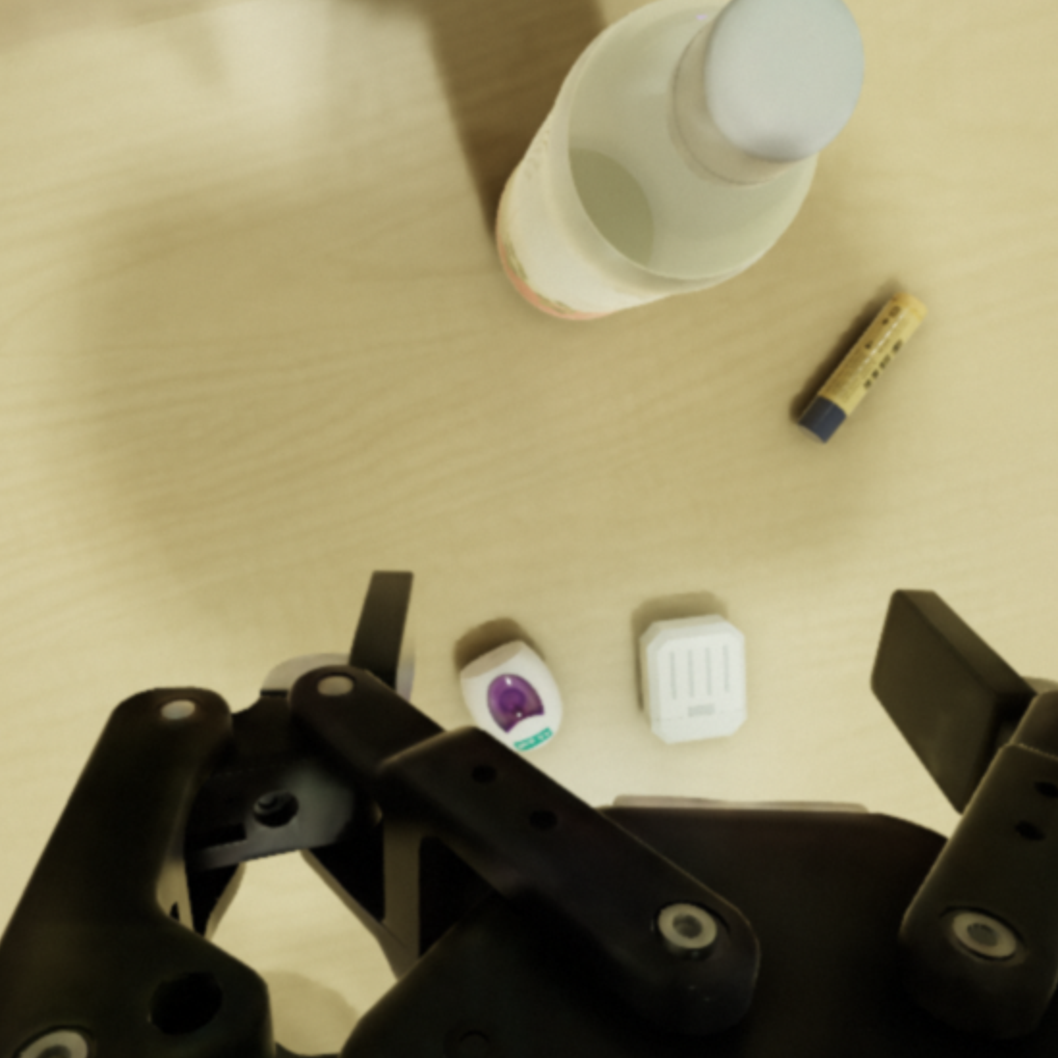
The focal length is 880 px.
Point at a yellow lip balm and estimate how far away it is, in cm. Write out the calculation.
Location: (854, 374)
Opposite edges: (834, 402), (915, 298)
Apparent size = sqrt((915 - 834)**2 + (402 - 298)**2) = 132 px
Real size ~ 5.2 cm
Depth = focal length * real size / apparent size = 880 * 5.2 / 132 = 34.7 cm
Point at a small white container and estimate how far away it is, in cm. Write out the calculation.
Location: (534, 714)
Opposite edges: (489, 651), (537, 747)
Apparent size = sqrt((537 - 489)**2 + (747 - 651)**2) = 107 px
Real size ~ 4.7 cm
Depth = focal length * real size / apparent size = 880 * 4.7 / 107 = 38.7 cm
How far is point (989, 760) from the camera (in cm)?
13.0
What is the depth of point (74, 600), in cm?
37.1
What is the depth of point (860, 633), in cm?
41.4
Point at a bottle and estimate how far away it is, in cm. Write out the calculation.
Location: (640, 238)
Opposite edges: (576, 63), (705, 288)
Apparent size = sqrt((705 - 576)**2 + (288 - 63)**2) = 259 px
Real size ~ 6.0 cm
Depth = focal length * real size / apparent size = 880 * 6.0 / 259 = 20.4 cm
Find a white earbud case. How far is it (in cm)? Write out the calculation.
Location: (688, 708)
Opposite edges: (689, 618), (698, 739)
Apparent size = sqrt((698 - 689)**2 + (739 - 618)**2) = 121 px
Real size ~ 5.4 cm
Depth = focal length * real size / apparent size = 880 * 5.4 / 121 = 39.3 cm
